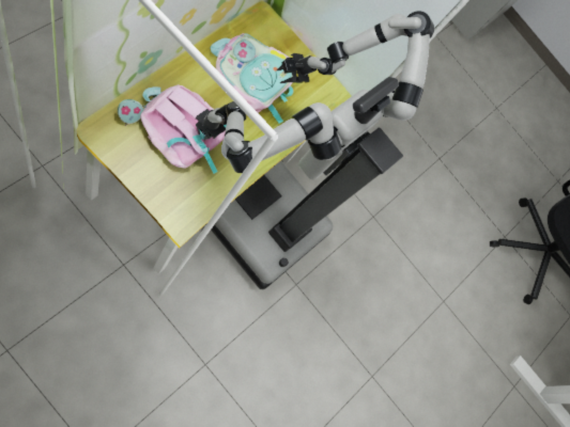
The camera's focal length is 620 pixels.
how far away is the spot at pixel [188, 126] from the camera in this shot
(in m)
The photo places the spot at pixel [188, 126] at a depth of 2.31 meters.
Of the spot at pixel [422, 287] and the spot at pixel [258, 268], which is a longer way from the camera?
In this photo, of the spot at pixel [422, 287] and the spot at pixel [258, 268], the more distant one is the spot at pixel [422, 287].
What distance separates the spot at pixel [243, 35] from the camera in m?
The photo places the spot at pixel [243, 35] at a depth of 2.52 meters.
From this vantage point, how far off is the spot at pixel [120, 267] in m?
The spot at pixel [120, 267] is at a depth of 2.88 meters.
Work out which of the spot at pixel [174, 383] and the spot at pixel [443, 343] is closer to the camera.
Of the spot at pixel [174, 383] and the spot at pixel [443, 343], the one in front from the camera's view is the spot at pixel [174, 383].
